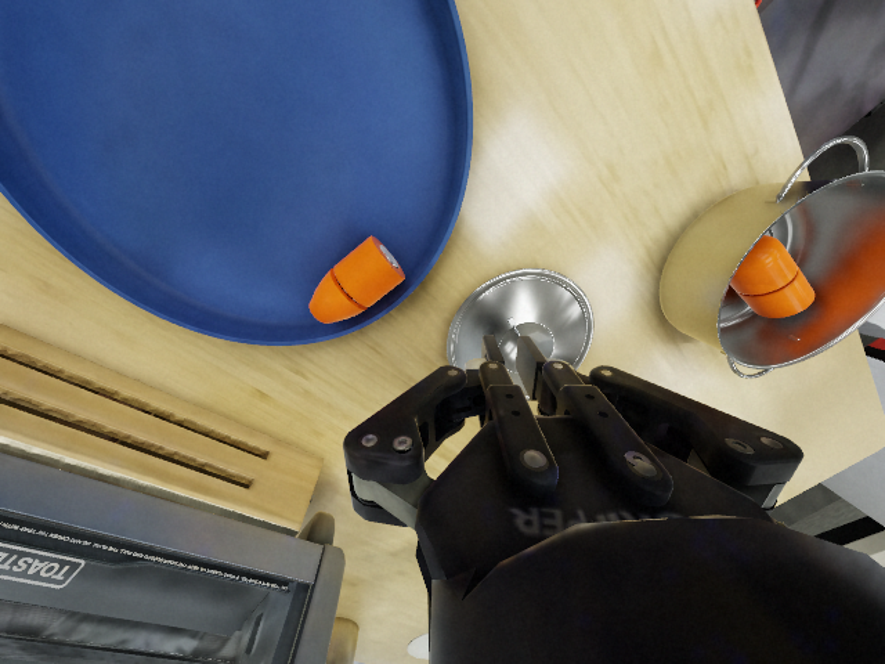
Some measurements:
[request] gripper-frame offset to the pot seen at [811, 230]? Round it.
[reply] 0.23 m to the right, then 0.07 m up, then 0.07 m forward
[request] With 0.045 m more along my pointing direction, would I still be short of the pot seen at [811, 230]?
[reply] Yes
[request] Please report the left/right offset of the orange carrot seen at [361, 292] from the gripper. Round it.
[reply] 0.09 m to the left
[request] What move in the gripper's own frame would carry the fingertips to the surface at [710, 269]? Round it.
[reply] 0.13 m to the right, then 0.04 m up, then 0.03 m forward
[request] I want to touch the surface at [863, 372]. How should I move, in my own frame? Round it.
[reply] 0.39 m to the right, then 0.07 m down, then 0.10 m forward
